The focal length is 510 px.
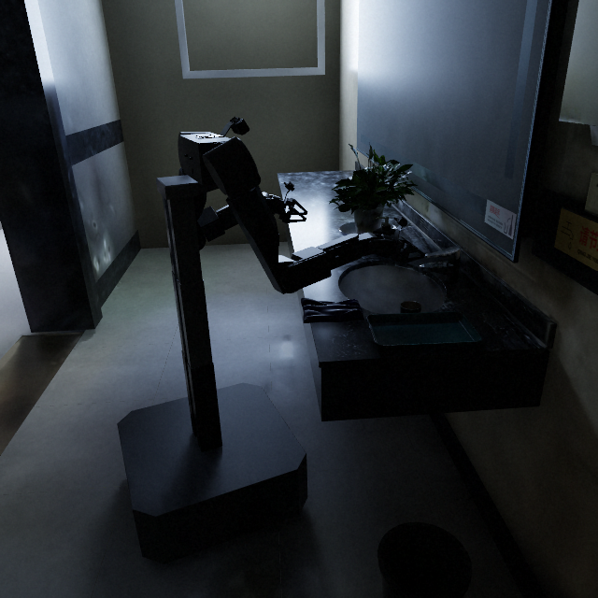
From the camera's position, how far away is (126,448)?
1.864m

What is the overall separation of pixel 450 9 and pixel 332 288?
102.1 cm

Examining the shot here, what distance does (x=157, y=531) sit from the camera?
159.4 centimetres

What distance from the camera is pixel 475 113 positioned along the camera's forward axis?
156.4cm

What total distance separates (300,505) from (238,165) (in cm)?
120.9

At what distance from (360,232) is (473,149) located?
0.716m

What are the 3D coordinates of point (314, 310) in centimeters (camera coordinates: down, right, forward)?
(3.6, 4.7, 154.1)

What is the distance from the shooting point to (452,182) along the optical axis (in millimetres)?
1780

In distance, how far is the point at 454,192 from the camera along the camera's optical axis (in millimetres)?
1768

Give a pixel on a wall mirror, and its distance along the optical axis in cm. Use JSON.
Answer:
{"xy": [416, 78], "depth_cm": 212.0}

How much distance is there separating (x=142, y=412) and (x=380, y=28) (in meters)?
2.250

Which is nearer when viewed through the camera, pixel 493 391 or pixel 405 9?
pixel 493 391

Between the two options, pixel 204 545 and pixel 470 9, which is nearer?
pixel 470 9

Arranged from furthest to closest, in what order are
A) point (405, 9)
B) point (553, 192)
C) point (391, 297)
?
point (405, 9) > point (391, 297) > point (553, 192)

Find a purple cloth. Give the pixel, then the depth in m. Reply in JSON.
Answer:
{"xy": [352, 306], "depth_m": 1.556}

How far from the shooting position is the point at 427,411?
1.379 meters

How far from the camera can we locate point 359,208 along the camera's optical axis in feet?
7.125

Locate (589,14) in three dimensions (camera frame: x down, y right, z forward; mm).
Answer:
(-537, 548, 956)

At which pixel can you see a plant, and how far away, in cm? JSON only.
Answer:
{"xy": [364, 193], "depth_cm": 214.6}

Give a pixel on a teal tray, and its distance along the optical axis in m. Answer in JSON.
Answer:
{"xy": [426, 327], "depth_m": 1.435}

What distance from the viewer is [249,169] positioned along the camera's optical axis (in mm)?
1341
